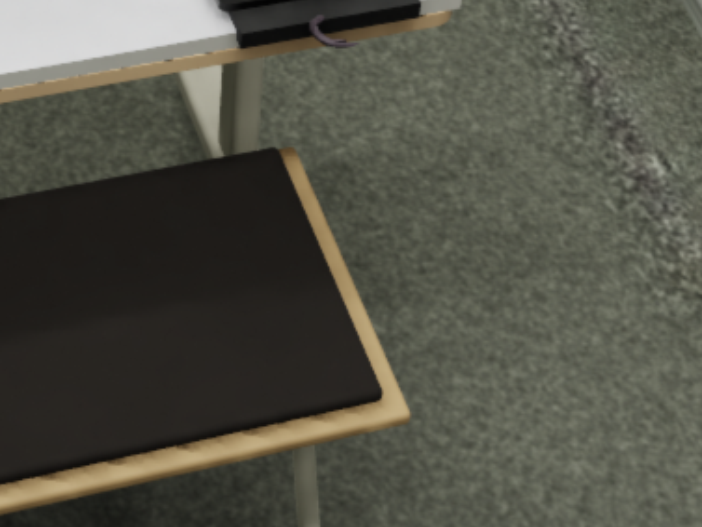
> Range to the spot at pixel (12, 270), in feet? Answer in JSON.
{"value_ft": 8.8}
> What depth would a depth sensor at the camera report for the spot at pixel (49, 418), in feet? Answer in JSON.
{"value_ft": 8.5}
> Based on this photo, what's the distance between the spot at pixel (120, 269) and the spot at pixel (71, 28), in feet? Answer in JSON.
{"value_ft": 0.8}
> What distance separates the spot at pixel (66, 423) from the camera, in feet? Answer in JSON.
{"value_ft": 8.5}
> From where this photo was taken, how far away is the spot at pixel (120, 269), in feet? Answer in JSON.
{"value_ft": 8.9}
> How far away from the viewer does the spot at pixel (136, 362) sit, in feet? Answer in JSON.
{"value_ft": 8.6}
